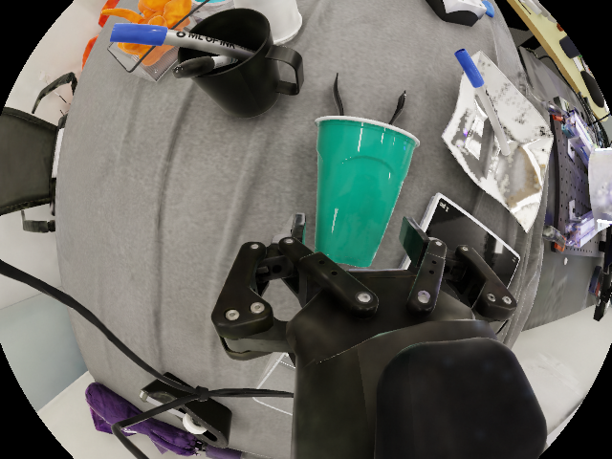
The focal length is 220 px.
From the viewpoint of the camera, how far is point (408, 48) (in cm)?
21.8

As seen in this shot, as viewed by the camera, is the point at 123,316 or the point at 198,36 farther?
the point at 123,316

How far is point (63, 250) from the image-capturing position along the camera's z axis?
0.857 feet

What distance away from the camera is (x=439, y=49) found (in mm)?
212

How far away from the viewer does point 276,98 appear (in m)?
0.22

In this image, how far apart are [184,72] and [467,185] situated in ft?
1.04

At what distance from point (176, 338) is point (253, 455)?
0.34 metres

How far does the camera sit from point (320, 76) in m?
0.23

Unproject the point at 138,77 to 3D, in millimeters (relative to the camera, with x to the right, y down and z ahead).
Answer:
(-266, -240, 227)

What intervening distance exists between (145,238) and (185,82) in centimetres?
22.0

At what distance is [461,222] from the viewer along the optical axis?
223 millimetres

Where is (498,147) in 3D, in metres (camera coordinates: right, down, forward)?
(0.278, -0.118, 0.225)

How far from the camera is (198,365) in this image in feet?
0.88

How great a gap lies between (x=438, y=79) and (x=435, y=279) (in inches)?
11.49

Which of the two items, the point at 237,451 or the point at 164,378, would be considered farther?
the point at 237,451

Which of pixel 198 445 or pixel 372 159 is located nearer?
pixel 372 159

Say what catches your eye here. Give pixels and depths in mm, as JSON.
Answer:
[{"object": "marker pen", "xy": [179, 38], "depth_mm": 114}, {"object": "green cup", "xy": [357, 150], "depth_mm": 154}]

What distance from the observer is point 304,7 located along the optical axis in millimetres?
212
